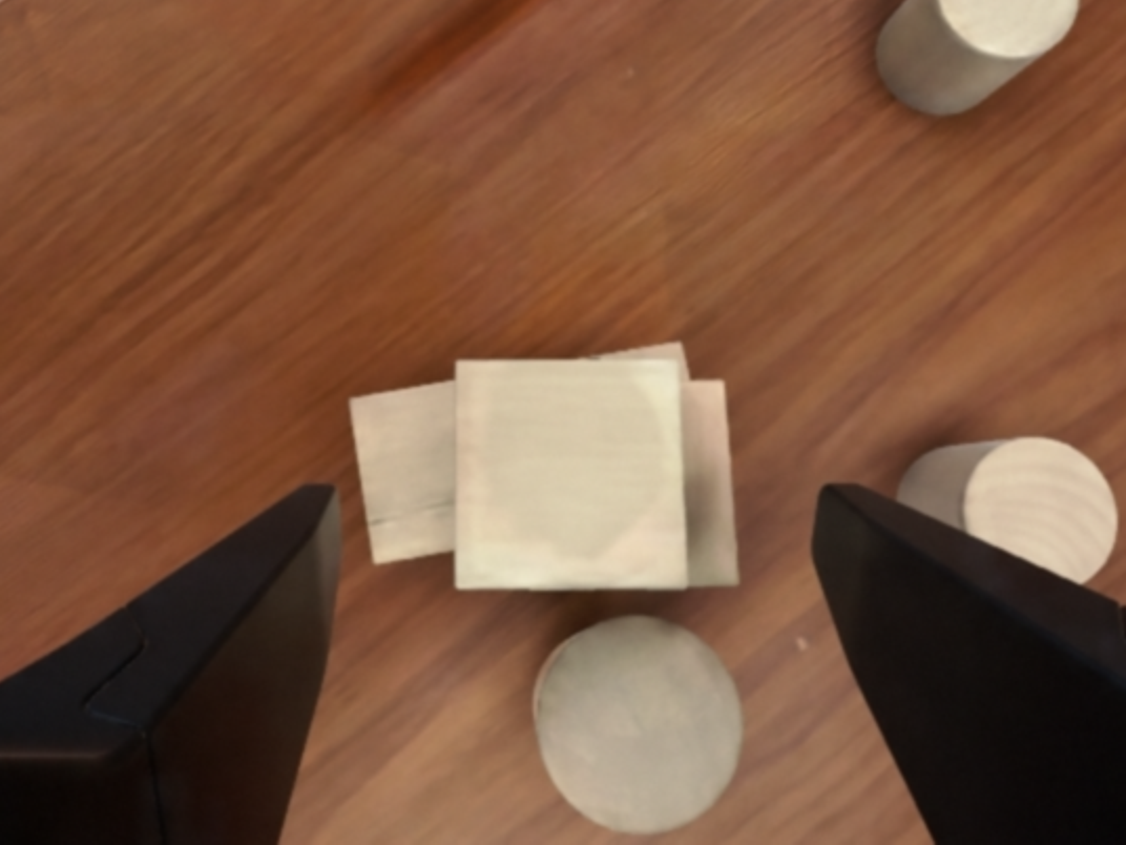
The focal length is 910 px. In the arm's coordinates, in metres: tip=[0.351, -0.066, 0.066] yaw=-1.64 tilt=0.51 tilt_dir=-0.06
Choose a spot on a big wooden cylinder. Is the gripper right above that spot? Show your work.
Big wooden cylinder: pixel (639, 749)
Spot straight below the gripper: (574, 523)
Gap right in the picture: about 0.011 m
Gap up in the picture: about -0.034 m
Picture right, in the arm's axes = (cos(yaw), sin(yaw)) = (cos(-1.64), sin(-1.64)) = (-0.069, -0.998)
Picture up, in the arm's axes = (-sin(yaw), cos(yaw)) = (0.998, -0.069)
Move = gap right * picture right + gap up * picture up = 0.011 * (-0.069, -0.998) + (-0.034) * (0.998, -0.069) = (-0.035, -0.009) m
New position = tip + move = (0.351, -0.066) + (-0.035, -0.009) = (0.316, -0.075) m
Length of the move = sqrt((-0.035)^2 + (-0.009)^2) = 0.036 m
Lined up (within 0.02 m)? 0.036 >= 0.02, so no
